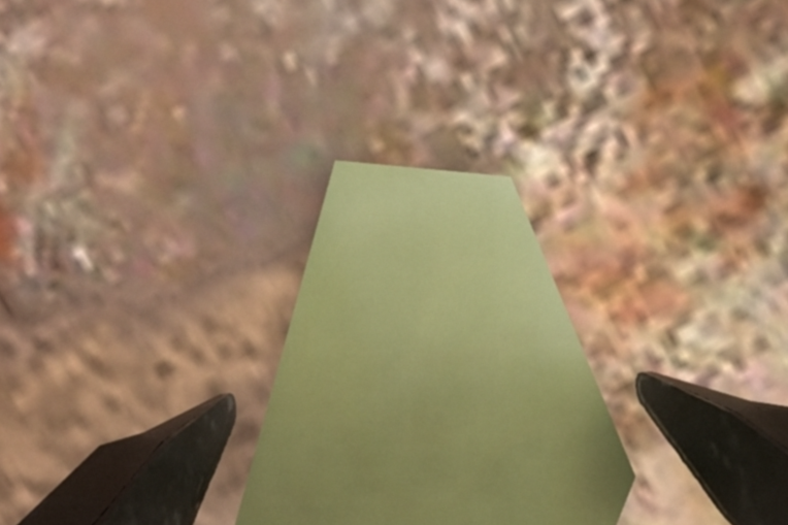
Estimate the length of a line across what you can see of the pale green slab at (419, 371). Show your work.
Actual size: about 8.6 cm
Opposite edges: (286, 335), (614, 425)
Size in pixels = sqrt((614 - 286)^2 + (425 - 335)^2) = 340 px
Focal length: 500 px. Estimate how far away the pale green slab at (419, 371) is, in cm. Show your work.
Depth = focal length * actual size / size in pixels = 500 * 8.6 / 340 = 12.6 cm
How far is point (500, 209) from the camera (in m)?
0.124
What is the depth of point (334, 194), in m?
0.123
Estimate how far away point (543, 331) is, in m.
0.125
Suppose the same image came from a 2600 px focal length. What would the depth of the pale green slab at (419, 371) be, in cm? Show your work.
Depth = focal length * actual size / size in pixels = 2600 * 8.6 / 340 = 65.8 cm
